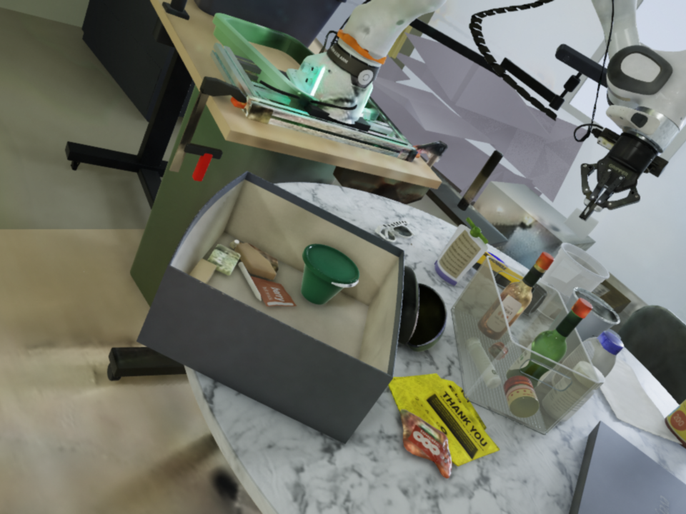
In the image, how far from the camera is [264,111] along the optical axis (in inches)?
47.84

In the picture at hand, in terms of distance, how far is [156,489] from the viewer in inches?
52.94

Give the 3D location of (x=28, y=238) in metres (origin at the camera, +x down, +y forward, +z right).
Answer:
(-0.057, 1.790, -0.945)

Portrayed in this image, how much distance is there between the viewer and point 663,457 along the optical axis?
1025mm

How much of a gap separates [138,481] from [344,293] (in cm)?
74.8

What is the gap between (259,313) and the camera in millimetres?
632

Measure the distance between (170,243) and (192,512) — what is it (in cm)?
72.9

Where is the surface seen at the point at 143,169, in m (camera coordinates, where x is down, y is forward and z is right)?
(-0.334, 2.271, -0.760)

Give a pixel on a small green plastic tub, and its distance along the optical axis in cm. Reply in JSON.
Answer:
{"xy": [337, 275], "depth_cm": 86.2}

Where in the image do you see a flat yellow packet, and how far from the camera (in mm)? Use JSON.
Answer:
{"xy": [456, 421], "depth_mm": 829}

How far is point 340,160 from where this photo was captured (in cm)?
131.2

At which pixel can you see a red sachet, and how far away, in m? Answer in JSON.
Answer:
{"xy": [421, 441], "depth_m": 0.752}

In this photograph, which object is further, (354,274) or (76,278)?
(76,278)

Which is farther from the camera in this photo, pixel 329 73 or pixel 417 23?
pixel 417 23

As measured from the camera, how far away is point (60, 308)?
163.0 centimetres

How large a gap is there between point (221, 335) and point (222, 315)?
26 millimetres

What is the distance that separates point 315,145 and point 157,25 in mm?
579

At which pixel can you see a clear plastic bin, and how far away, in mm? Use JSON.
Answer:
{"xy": [573, 376], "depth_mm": 847}

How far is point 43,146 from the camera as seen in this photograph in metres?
2.21

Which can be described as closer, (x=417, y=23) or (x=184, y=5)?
(x=184, y=5)

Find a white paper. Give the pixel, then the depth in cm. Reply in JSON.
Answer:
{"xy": [627, 397], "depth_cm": 114.5}

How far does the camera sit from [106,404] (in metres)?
1.46
